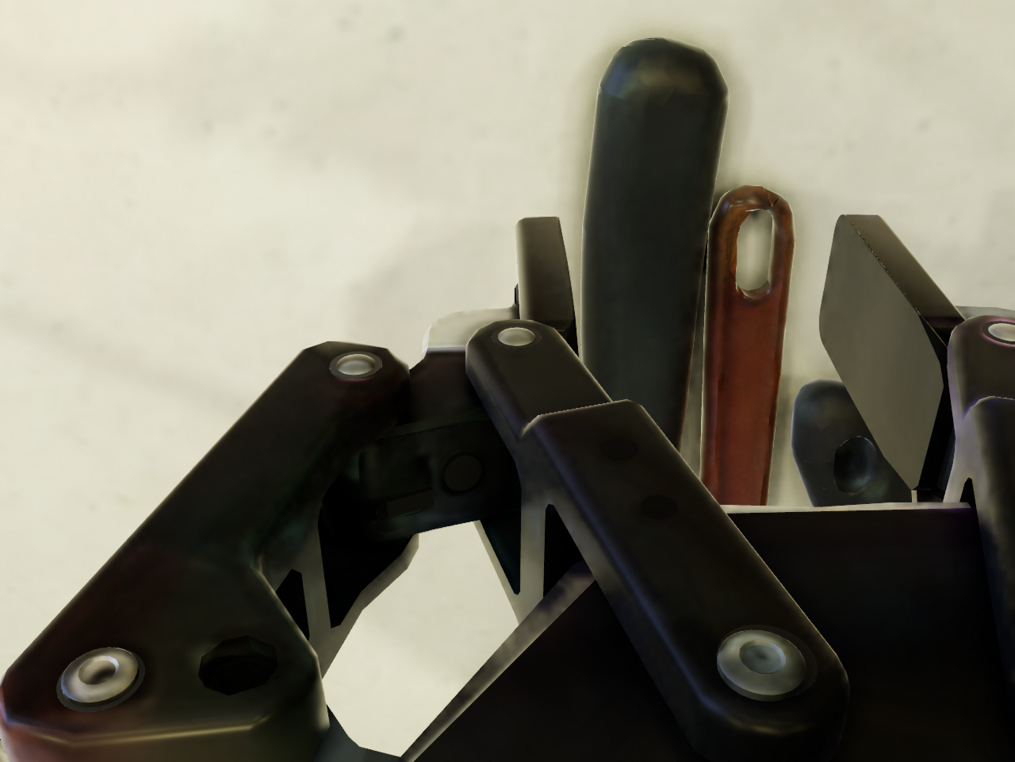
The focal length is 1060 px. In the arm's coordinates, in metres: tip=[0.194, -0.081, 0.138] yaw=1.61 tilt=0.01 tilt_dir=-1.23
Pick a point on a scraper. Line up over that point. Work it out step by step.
Scraper: at (750, 348)
Going straight down, the gripper lands at: (641, 126)
Gap right in the picture: about 0.033 m
Gap up in the picture: about -0.061 m
Picture right, in the arm's axes = (cos(yaw), sin(yaw)) = (cos(1.61), sin(1.61)) = (-0.039, 0.999)
Picture up, in the arm's axes = (-sin(yaw), cos(yaw)) = (-0.999, -0.039)
Move = gap right * picture right + gap up * picture up = 0.033 * (-0.039, 0.999) + (-0.061) * (-0.999, -0.039) = (0.060, 0.035) m
Target = tip + move = (0.194, -0.081) + (0.060, 0.035) = (0.254, -0.046) m
Length of the move = sqrt(0.060^2 + 0.035^2) = 0.069 m
Lined up before moving (within 0.02 m)? 0.069 >= 0.02, so no
